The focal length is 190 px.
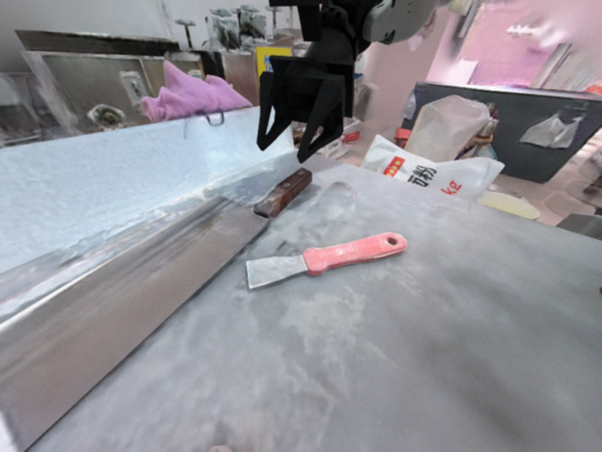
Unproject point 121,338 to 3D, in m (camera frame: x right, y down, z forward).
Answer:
(-0.121, 0.076, 0.129)

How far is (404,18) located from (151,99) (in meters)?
0.348

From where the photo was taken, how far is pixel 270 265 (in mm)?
179

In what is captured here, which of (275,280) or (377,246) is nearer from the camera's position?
(275,280)

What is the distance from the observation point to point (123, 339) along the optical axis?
12.8 cm

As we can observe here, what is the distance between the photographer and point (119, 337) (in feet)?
0.423

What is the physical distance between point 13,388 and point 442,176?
1.350m

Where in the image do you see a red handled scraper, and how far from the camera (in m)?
(362, 250), 0.199 m

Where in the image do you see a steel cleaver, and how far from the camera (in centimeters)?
(40, 357), 12.0 centimeters

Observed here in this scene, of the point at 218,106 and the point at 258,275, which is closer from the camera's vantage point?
the point at 258,275

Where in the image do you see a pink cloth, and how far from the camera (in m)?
[179, 89], 0.247 m

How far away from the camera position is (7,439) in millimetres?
95

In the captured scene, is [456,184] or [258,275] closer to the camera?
[258,275]

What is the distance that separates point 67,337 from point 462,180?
1357 mm

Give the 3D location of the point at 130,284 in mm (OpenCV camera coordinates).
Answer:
(-140, 48, 157)

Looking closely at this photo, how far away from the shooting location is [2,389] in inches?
4.26

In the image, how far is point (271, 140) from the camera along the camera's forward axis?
24.1 centimetres

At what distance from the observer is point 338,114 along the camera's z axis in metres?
0.220

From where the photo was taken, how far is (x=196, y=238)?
19.7 cm
